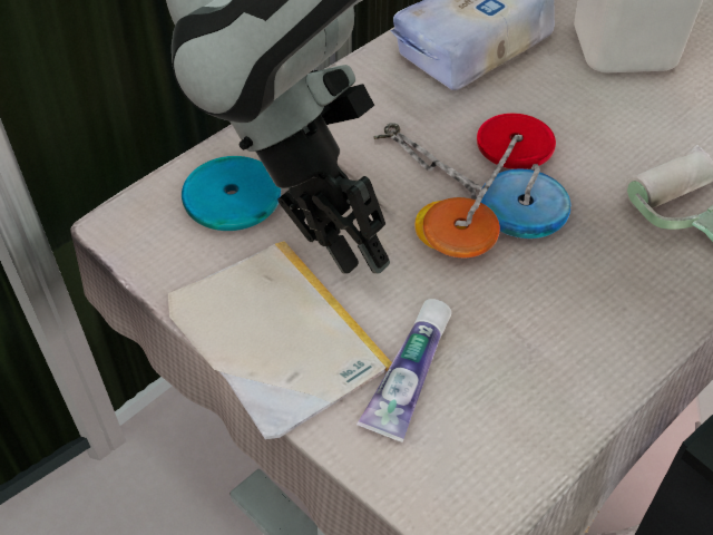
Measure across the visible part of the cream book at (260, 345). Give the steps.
Actual size ≈ 15.1 cm
Edge pixels: (223, 375), (329, 292)
Size in the image = √((329 - 223)² + (375 - 292)²) = 135 px
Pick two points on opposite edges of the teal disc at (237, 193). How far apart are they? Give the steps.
Actual size ≈ 11.7 cm
Edge pixels: (181, 193), (280, 193)
Size in the image = 280 - 181 = 99 px
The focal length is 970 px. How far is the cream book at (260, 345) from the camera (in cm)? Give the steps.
Depth = focal length × actual size / size in the image = 970 × 15.1 / 135 = 108.5 cm
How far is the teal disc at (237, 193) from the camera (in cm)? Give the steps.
Depth = focal length × actual size / size in the image = 970 × 11.7 / 99 = 114.6 cm
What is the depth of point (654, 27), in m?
1.255
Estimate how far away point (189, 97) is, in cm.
81.2
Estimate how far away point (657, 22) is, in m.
1.250
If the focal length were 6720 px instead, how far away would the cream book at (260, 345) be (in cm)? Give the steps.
Depth = focal length × actual size / size in the image = 6720 × 15.1 / 135 = 751.6 cm
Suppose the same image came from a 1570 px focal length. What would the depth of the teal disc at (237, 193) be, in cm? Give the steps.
Depth = focal length × actual size / size in the image = 1570 × 11.7 / 99 = 185.5 cm
